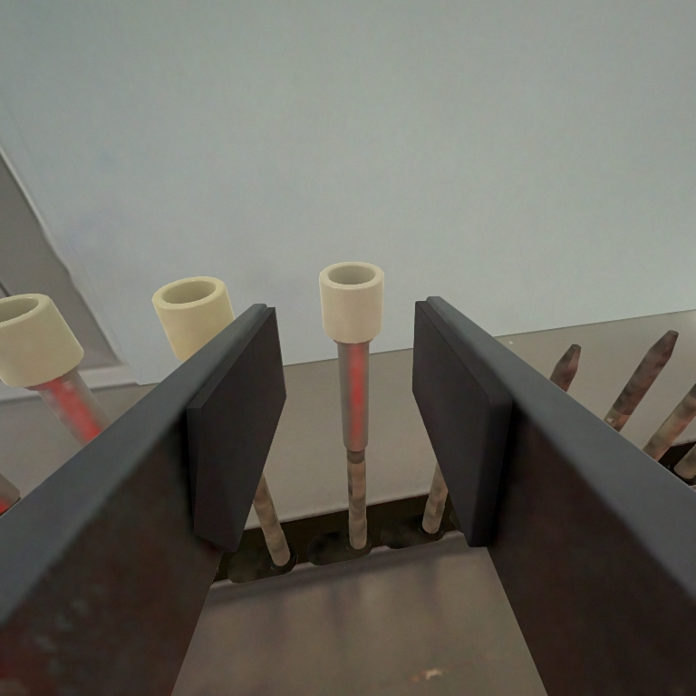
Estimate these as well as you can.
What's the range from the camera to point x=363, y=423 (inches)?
5.8
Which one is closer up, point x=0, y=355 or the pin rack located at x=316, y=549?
point x=0, y=355
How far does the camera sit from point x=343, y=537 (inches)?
8.9
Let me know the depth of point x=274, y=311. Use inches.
3.5
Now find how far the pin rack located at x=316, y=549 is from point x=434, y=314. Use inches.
8.1
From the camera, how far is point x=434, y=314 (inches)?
3.1
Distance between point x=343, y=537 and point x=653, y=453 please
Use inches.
8.5
